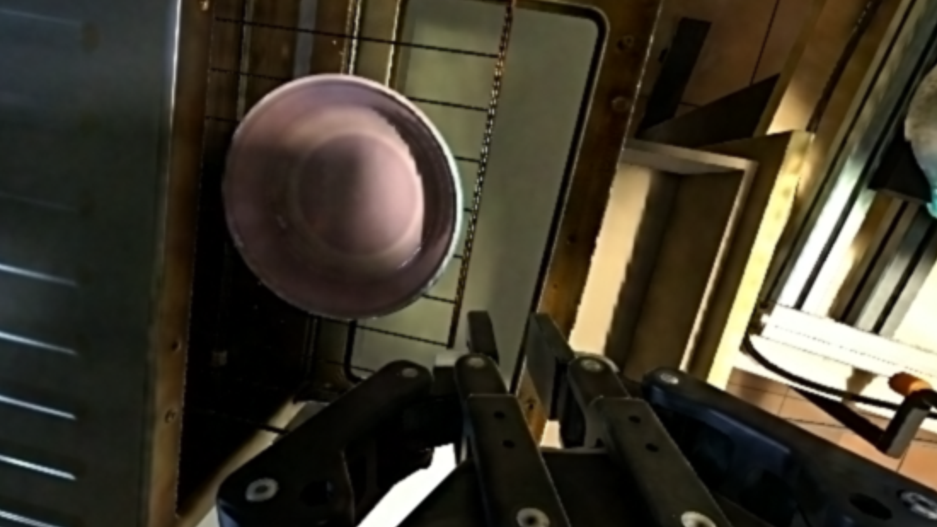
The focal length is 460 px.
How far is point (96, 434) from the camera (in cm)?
18.9
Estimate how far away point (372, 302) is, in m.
0.24
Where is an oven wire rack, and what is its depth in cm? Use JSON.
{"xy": [474, 214], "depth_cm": 25.3}
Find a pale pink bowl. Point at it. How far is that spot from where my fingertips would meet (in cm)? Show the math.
Where the fingertips would meet: at (505, 336), depth ≈ 17.1 cm
Pale pink bowl: at (385, 191), depth ≈ 24.8 cm
Ahead = object depth - fingertip depth = 24.8 - 17.1 = 7.7 cm
Right of the fingertips ≈ -5.2 cm
Down from the fingertips ≈ -6.9 cm
Distance = sqrt(ahead^2 + right^2 + down^2) = sqrt(7.7^2 + (-5.2)^2 + (-6.9)^2) = 11.6 cm
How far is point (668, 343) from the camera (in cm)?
52.1
